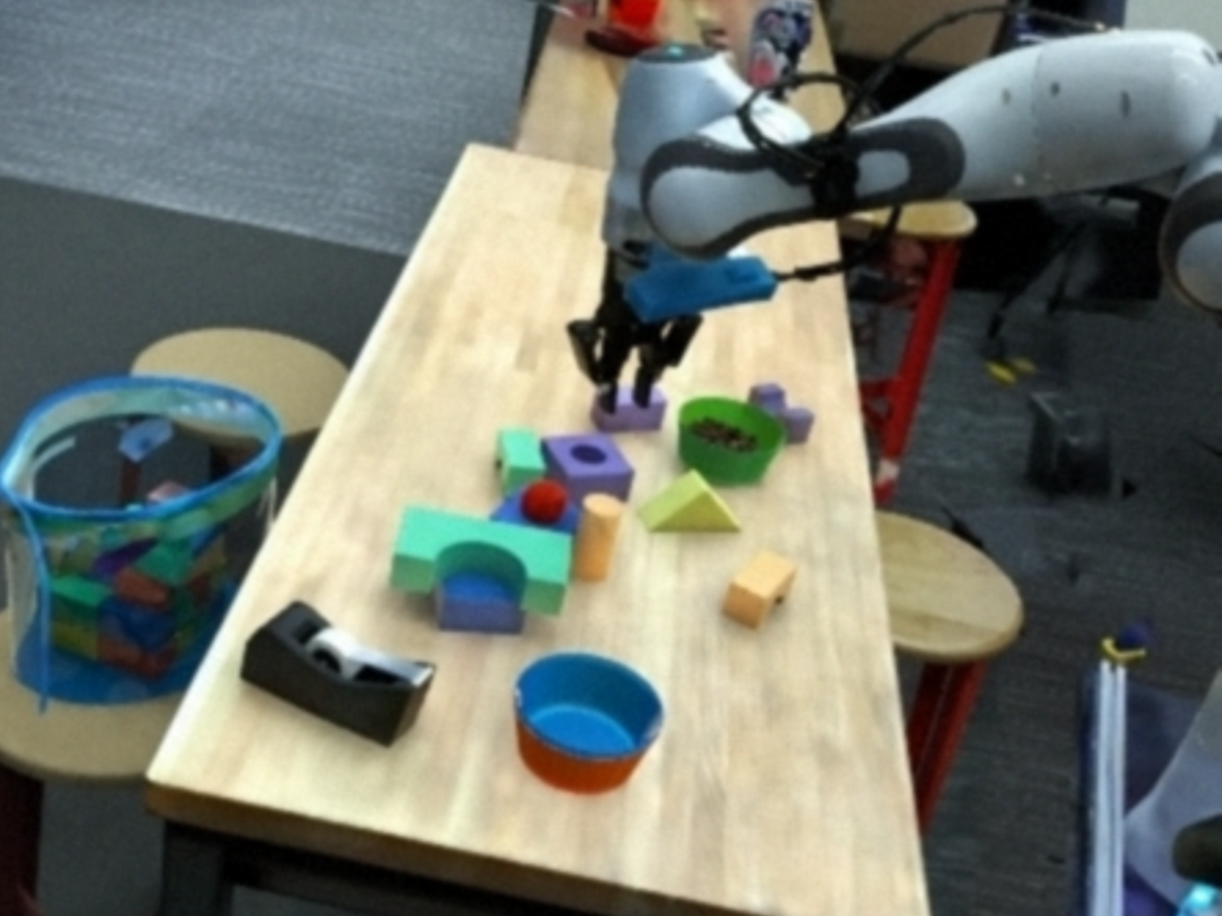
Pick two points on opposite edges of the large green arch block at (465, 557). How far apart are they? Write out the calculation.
Physical size ≈ 15.1 cm
Edge pixels: (394, 544), (567, 576)
Apparent size = √((567 - 394)² + (576 - 544)²) = 176 px
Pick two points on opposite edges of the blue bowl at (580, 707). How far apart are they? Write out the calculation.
Physical size ≈ 11.7 cm
Edge pixels: (515, 706), (662, 706)
Apparent size = 662 - 515 = 147 px
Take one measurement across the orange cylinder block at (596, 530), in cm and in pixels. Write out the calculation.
Physical size ≈ 8.6 cm
Edge pixels: (585, 581), (605, 493)
Apparent size = √((605 - 585)² + (581 - 493)²) = 90 px
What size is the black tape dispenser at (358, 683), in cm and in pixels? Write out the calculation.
Physical size ≈ 14.5 cm
Edge pixels: (253, 633), (418, 712)
Apparent size = √((418 - 253)² + (712 - 633)²) = 183 px
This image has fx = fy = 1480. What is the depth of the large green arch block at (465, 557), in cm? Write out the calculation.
Distance from the camera = focal length × physical size / apparent size = 1480 × 15.1 / 176 = 127.0 cm
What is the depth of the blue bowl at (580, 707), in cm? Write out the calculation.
Distance from the camera = focal length × physical size / apparent size = 1480 × 11.7 / 147 = 117.8 cm
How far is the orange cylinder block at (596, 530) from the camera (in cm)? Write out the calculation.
Distance from the camera = focal length × physical size / apparent size = 1480 × 8.6 / 90 = 141.4 cm
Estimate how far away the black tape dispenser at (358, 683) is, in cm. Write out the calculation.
Distance from the camera = focal length × physical size / apparent size = 1480 × 14.5 / 183 = 117.3 cm
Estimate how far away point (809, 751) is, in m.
1.250
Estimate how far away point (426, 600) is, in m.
1.340
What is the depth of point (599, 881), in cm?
109.0
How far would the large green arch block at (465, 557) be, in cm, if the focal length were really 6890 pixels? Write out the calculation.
Distance from the camera = focal length × physical size / apparent size = 6890 × 15.1 / 176 = 591.1 cm
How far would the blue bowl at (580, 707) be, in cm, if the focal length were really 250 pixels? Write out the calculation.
Distance from the camera = focal length × physical size / apparent size = 250 × 11.7 / 147 = 19.9 cm
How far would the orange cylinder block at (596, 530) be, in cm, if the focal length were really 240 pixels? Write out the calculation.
Distance from the camera = focal length × physical size / apparent size = 240 × 8.6 / 90 = 22.9 cm
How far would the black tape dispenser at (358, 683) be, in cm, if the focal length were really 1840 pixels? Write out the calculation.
Distance from the camera = focal length × physical size / apparent size = 1840 × 14.5 / 183 = 145.8 cm
